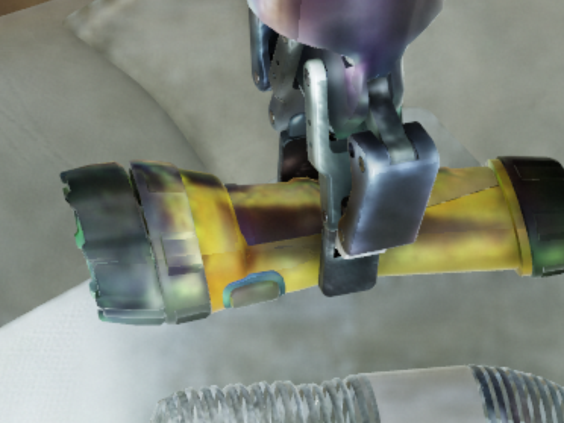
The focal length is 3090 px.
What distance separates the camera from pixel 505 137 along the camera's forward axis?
5.007 ft

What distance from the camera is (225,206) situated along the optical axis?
1181 mm

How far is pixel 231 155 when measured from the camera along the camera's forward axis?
1.577 meters

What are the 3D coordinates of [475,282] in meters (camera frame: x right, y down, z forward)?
(0.079, 0.029, 1.267)

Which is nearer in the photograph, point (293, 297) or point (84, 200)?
point (84, 200)

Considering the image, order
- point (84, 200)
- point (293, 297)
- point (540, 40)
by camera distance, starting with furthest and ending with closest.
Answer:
1. point (540, 40)
2. point (293, 297)
3. point (84, 200)

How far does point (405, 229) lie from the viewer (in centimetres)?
113.4

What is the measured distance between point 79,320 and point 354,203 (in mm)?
161

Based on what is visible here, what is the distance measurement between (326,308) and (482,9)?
33.2 cm

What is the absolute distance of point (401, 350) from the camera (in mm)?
1242

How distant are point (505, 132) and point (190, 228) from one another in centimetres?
38.8

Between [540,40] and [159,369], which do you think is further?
[540,40]

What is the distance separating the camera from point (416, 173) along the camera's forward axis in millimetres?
1101

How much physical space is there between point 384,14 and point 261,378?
196 mm

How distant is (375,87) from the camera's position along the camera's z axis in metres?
1.113

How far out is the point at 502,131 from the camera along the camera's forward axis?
152.7 centimetres

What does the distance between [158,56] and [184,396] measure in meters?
0.498

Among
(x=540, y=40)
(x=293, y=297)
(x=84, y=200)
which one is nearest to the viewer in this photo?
(x=84, y=200)

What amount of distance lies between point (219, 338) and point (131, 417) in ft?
0.173

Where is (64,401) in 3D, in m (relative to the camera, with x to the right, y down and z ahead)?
(-0.085, 0.074, 1.207)

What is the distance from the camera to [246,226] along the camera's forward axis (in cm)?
118.3

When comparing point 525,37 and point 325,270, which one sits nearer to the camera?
point 325,270

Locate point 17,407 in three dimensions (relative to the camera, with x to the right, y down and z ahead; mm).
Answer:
(-103, 76, 1202)
